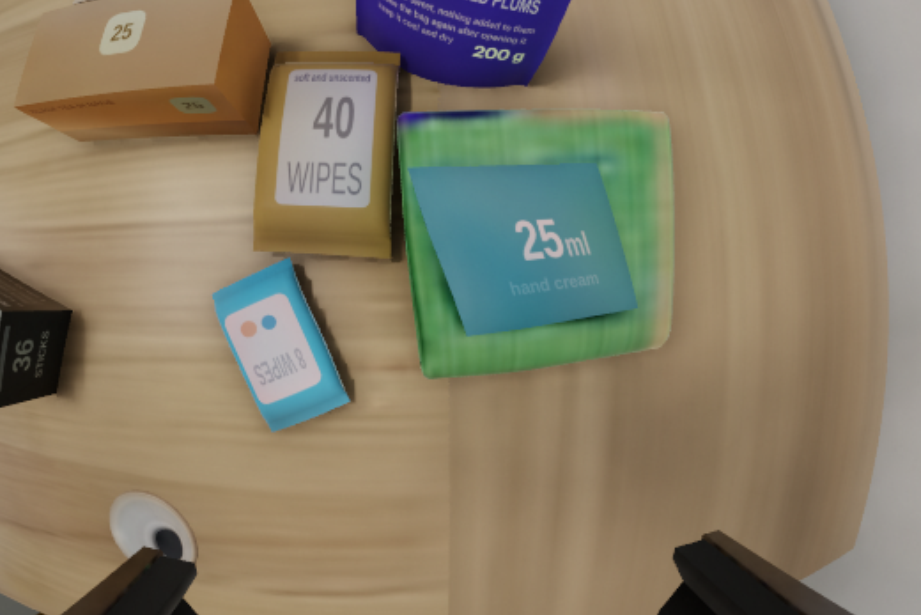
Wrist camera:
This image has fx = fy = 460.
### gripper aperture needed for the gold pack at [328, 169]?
around 8 cm

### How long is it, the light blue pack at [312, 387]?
around 9 cm

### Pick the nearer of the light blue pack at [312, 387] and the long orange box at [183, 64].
the long orange box

